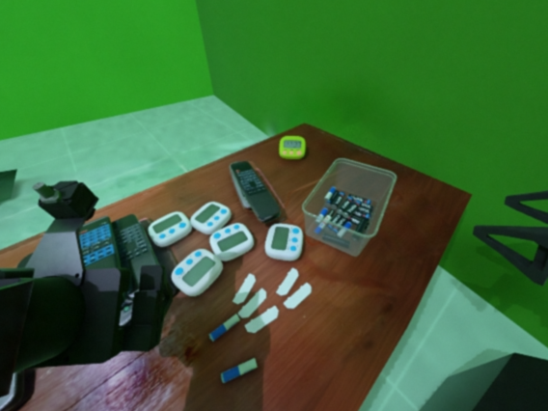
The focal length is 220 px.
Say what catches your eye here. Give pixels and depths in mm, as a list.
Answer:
- white timer (241,240): 410 mm
- black remote (256,189): 481 mm
- clear plastic box (352,180): 510 mm

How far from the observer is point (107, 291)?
0.17m

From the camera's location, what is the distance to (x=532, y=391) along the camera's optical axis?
0.33 m

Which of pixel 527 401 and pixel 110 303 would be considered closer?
pixel 110 303

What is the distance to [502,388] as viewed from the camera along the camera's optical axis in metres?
0.33

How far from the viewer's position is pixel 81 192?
0.19 meters

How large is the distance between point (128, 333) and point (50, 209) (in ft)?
0.39

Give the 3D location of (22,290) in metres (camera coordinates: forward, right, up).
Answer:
(0.119, -0.134, -0.045)

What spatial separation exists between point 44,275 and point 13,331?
2.87 inches

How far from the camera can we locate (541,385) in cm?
32.9

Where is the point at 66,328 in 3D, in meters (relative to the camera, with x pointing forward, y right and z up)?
(0.152, -0.141, -0.083)

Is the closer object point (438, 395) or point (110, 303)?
point (110, 303)

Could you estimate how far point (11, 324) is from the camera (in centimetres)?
11.3

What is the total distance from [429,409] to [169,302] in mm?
525

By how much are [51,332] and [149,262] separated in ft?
0.72

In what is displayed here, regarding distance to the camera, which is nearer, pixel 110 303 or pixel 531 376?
pixel 110 303

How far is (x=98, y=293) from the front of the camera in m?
0.17

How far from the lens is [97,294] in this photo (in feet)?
0.56
